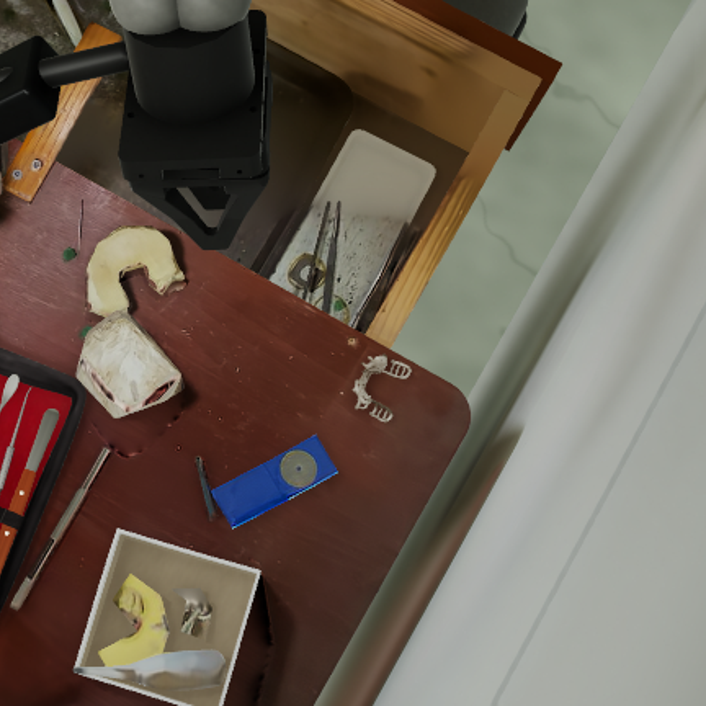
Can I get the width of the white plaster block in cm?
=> about 5.7 cm
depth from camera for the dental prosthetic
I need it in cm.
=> about 94.3 cm
